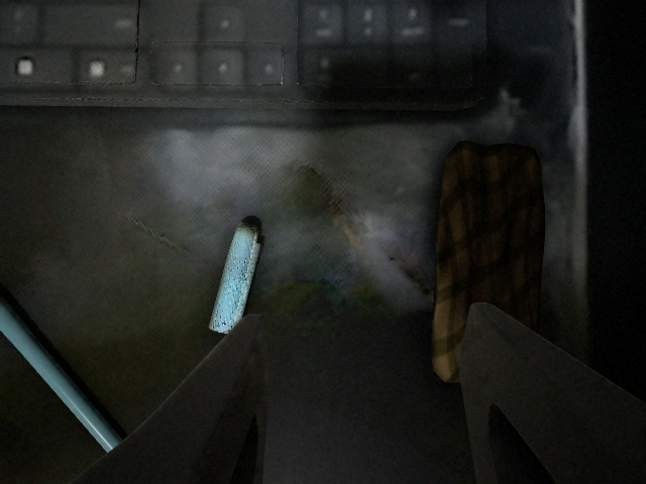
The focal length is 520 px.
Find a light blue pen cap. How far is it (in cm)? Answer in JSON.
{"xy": [231, 285], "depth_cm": 22.8}
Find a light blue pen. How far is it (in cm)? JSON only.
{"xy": [67, 391], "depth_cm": 23.0}
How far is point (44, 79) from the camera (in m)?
0.232
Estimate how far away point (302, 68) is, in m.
0.231
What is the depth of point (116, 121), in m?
0.245
